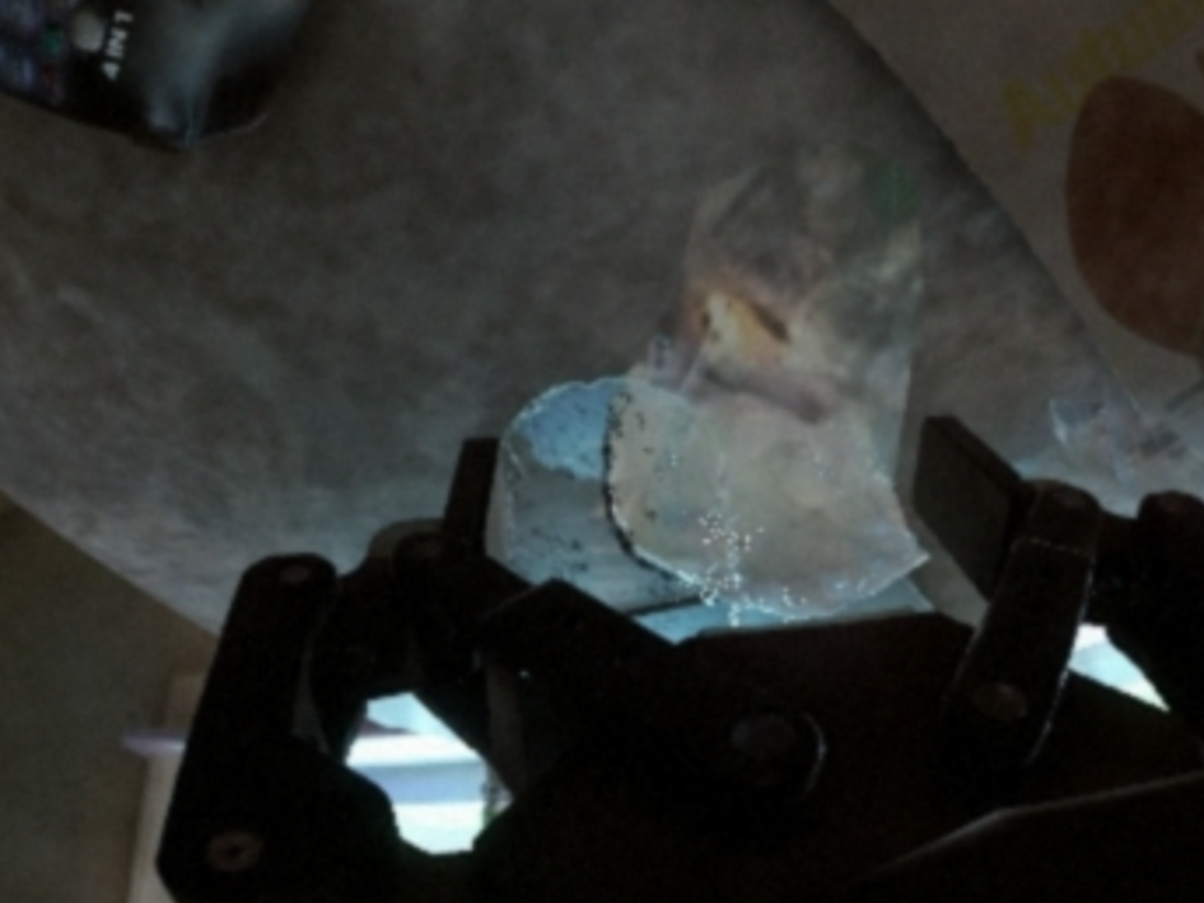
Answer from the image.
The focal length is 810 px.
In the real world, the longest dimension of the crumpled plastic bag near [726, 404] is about 9 cm.
